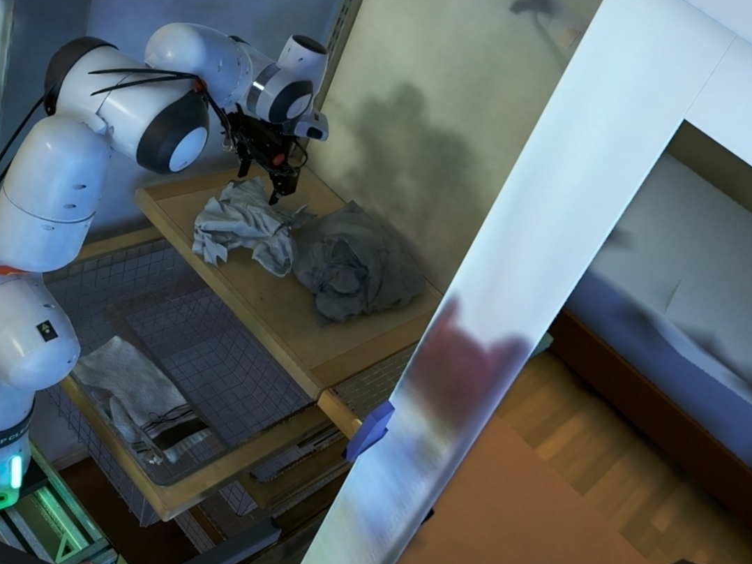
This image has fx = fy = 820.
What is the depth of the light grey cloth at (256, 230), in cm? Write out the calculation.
Real size ≈ 20.5 cm
Opposite edges: (205, 205), (297, 251)
Apparent size = √((297 − 205)² + (251 − 205)²) = 103 px
Distance = focal length × real size ÷ apparent size = 820 × 20.5 ÷ 103 = 163.2 cm
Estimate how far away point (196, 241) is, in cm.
161.7
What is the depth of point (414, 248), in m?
1.907
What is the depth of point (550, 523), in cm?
86.9
